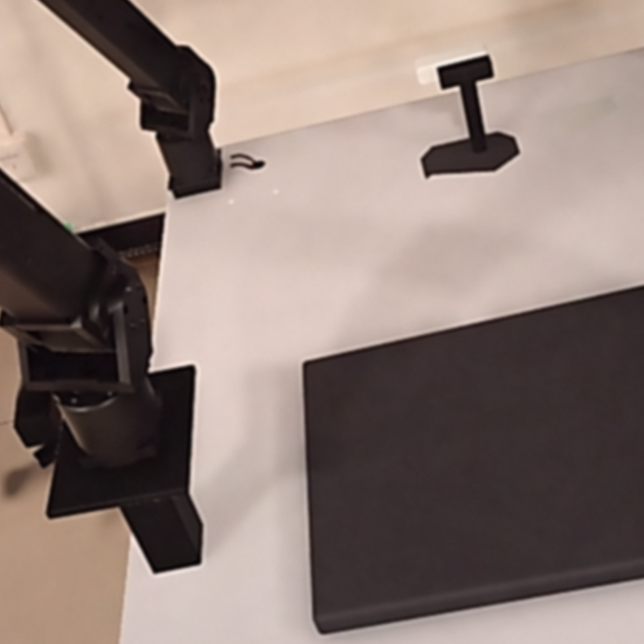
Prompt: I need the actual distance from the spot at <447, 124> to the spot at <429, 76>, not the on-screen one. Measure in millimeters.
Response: 109

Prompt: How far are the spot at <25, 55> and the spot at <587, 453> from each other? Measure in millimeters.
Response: 1614

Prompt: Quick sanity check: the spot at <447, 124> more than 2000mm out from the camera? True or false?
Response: false

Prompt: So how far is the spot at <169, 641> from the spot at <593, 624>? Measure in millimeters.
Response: 302

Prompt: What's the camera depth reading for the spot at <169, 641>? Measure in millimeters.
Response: 809

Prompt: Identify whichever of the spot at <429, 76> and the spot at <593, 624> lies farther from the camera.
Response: spot at <429, 76>

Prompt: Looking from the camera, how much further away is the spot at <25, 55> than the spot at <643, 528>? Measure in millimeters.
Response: 1329

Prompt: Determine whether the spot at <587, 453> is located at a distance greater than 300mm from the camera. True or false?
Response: true

